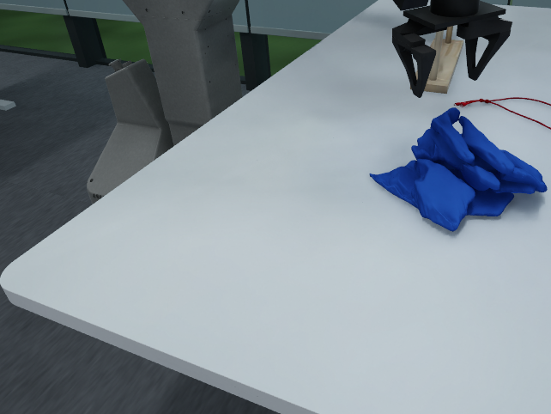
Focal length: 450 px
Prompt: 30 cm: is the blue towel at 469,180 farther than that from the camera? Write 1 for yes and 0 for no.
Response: 1

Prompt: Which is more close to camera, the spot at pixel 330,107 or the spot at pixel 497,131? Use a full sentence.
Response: Comparing the spot at pixel 330,107 with the spot at pixel 497,131, the nearer to the camera is the spot at pixel 497,131.

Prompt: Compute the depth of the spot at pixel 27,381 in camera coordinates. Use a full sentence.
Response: From where the picture was taken, the spot at pixel 27,381 is about 133.4 cm away.

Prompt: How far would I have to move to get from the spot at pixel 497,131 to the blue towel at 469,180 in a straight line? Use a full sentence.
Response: The distance of the spot at pixel 497,131 from the blue towel at 469,180 is about 24.1 cm.

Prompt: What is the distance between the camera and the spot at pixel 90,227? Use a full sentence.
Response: Seen from the camera, the spot at pixel 90,227 lies at a depth of 63.0 cm.

